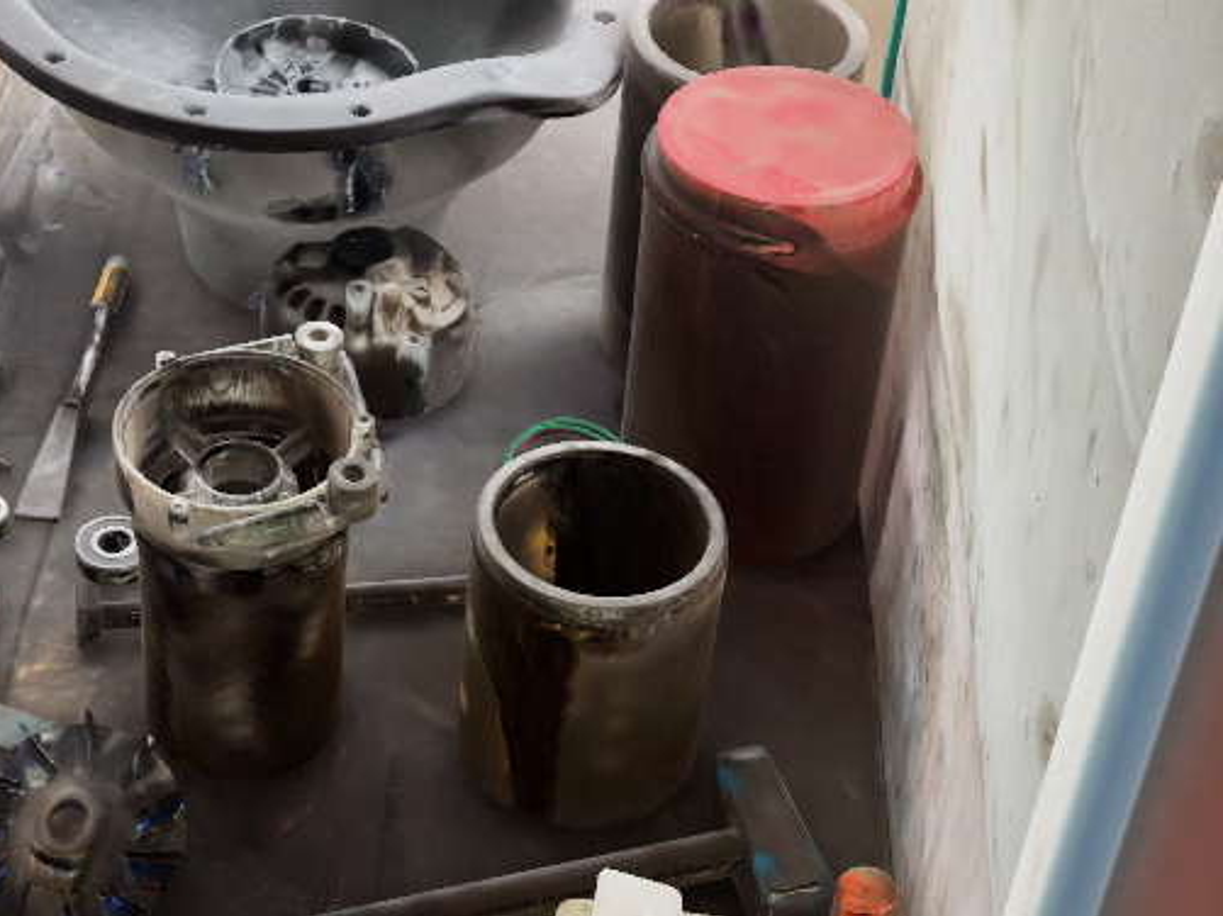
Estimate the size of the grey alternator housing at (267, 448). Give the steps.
Physical span ≈ 11.8 cm
Edges: (114, 479), (375, 427)
Span in the image = sqrt((375 - 114)^2 + (479 - 427)^2) = 266 px
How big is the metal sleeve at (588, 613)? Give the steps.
Physical span ≈ 18.0 cm
Edges: (555, 823), (615, 443)
Span in the image = sqrt((615 - 555)^2 + (823 - 443)^2) = 385 px
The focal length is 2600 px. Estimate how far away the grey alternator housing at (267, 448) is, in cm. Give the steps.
Depth = focal length * physical span / span in the image = 2600 * 11.8 / 266 = 115.3 cm
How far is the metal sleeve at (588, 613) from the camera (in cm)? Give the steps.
Depth = focal length * physical span / span in the image = 2600 * 18.0 / 385 = 121.6 cm
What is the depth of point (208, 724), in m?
1.214
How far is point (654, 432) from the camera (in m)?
1.332
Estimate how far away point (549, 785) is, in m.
1.207
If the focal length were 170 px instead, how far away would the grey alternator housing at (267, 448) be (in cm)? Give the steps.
Depth = focal length * physical span / span in the image = 170 * 11.8 / 266 = 7.5 cm
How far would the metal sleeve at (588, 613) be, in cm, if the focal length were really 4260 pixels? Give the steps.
Depth = focal length * physical span / span in the image = 4260 * 18.0 / 385 = 199.2 cm
